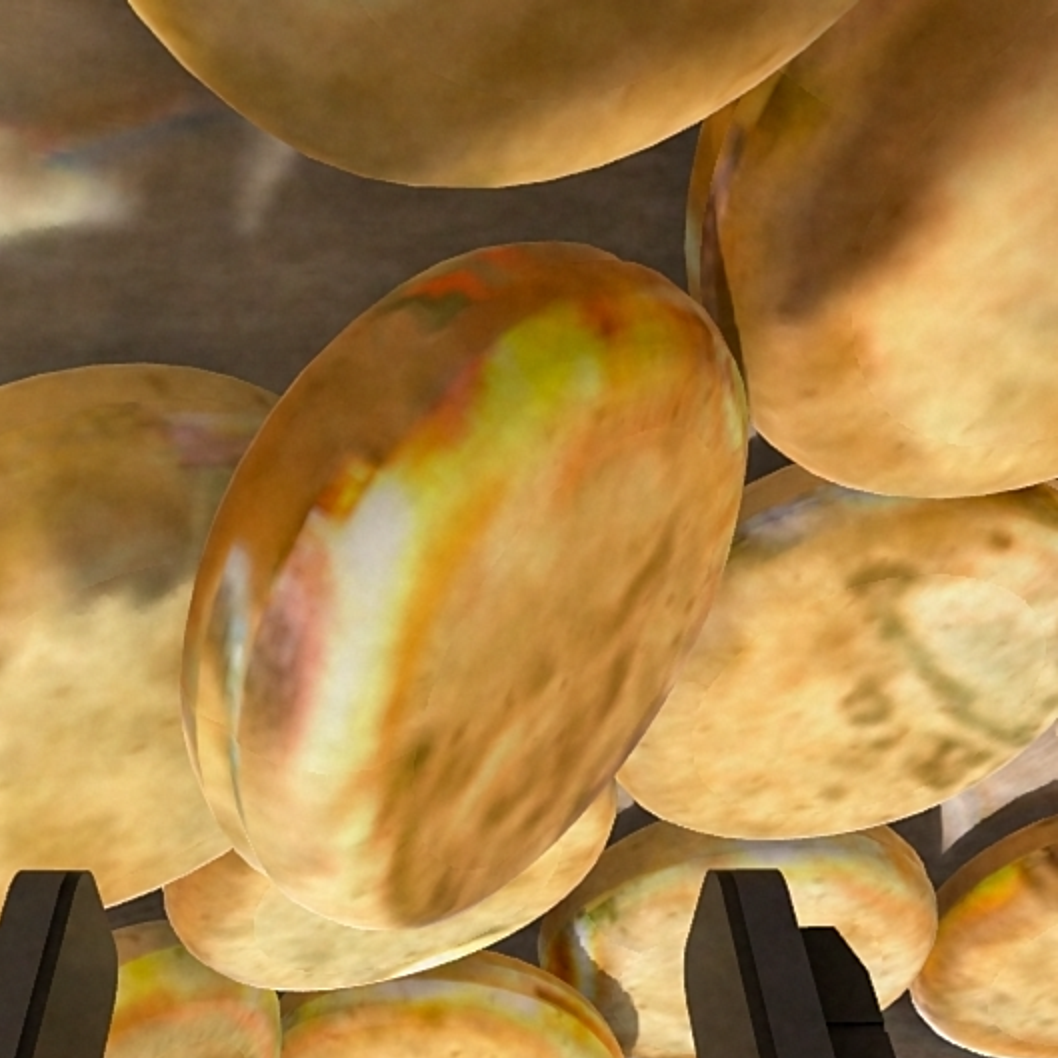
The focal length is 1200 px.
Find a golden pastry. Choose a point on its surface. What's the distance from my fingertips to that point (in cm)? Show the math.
Where the fingertips would meet: pixel (400, 923), depth ≈ 12.7 cm
Golden pastry: pixel (539, 483), depth ≈ 12.9 cm
Ahead = object depth − fingertip depth = 12.9 − 12.7 = 0.2 cm
Right of the fingertips ≈ 1.5 cm
Down from the fingertips ≈ -4.7 cm
Distance = √(ahead² + right² + down²) = √(0.2² + 1.5² + (-4.7)²) = 4.9 cm
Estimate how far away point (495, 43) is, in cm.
10.8
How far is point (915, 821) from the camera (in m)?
0.294
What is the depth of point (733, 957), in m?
0.113
